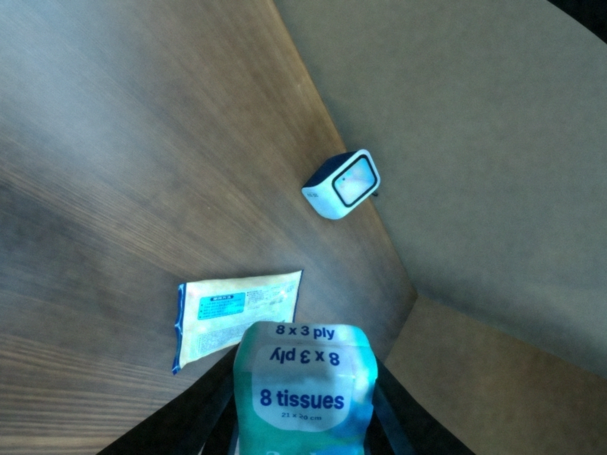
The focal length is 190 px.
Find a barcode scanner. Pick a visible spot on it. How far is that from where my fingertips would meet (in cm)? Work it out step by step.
Where the fingertips would meet: pixel (304, 353), depth ≈ 9.0 cm
Barcode scanner: pixel (334, 199), depth ≈ 34.0 cm
Forward = object depth − fingertip depth = 34.0 − 9.0 = 25.0 cm
Right of the fingertips ≈ 5.5 cm
Down from the fingertips ≈ -11.2 cm
Distance = √(forward² + right² + down²) = √(25.0² + 5.5² + (-11.2)²) = 27.9 cm
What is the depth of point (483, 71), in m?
0.201
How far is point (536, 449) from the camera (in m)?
0.488
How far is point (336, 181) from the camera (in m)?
0.364
